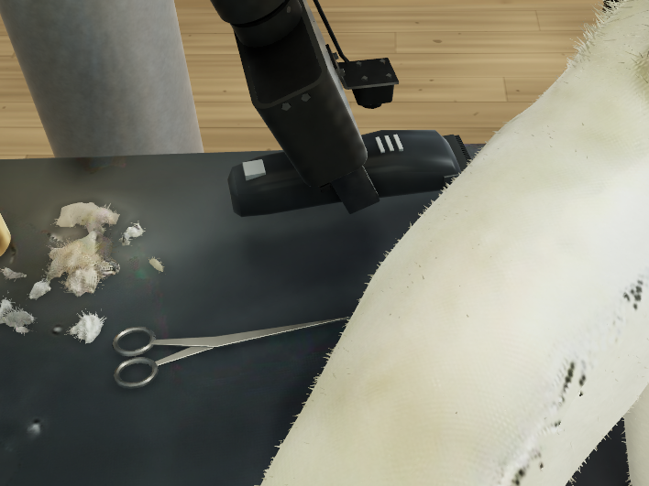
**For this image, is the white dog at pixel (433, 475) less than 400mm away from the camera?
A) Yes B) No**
A

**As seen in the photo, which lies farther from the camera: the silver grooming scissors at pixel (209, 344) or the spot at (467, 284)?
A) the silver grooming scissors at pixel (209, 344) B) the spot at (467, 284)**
A

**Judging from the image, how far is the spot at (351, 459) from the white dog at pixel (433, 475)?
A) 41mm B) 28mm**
B

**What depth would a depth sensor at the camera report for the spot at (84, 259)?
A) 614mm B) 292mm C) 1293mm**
A

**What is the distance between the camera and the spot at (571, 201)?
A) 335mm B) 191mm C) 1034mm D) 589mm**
A

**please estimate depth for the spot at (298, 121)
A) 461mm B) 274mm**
A

